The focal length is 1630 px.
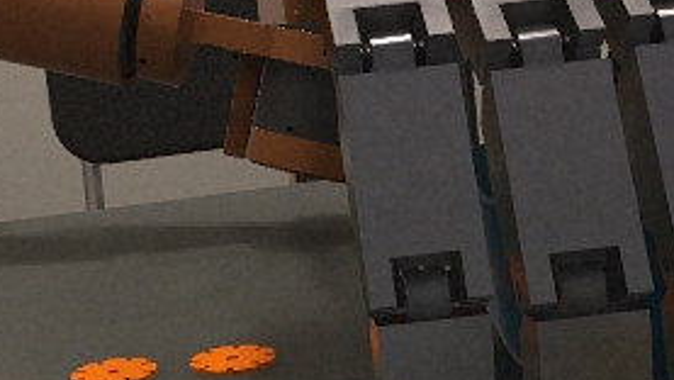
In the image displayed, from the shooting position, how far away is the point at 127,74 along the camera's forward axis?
82.4 cm

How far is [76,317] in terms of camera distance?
699 mm

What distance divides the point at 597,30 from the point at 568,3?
0.013 metres

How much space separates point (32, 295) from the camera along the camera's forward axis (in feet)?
2.448

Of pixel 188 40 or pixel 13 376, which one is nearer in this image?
pixel 13 376

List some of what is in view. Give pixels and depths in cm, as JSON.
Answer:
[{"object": "orange snowflake block", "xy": [208, 364], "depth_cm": 60.2}]

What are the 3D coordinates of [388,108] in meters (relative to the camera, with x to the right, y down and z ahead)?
(0.013, -0.021, 0.424)

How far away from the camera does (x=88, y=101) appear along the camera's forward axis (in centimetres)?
183.7

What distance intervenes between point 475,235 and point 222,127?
147.2cm

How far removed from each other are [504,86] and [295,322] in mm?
253

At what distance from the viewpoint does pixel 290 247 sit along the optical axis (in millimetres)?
795

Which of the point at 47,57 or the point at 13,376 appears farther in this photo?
the point at 47,57

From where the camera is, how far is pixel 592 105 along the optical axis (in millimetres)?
425

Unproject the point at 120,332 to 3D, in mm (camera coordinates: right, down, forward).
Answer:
(-89, 59, 668)

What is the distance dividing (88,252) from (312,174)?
0.441ft

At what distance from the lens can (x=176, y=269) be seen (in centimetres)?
77.2

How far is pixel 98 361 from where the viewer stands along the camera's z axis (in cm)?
62.8
